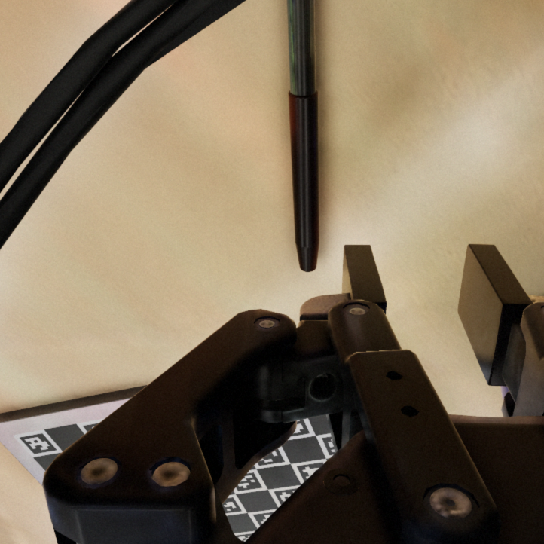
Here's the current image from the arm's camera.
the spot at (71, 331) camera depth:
28.7 cm.
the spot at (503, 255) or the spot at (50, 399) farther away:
The spot at (50, 399).
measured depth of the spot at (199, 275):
26.2 cm.
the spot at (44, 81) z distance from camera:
21.7 cm.
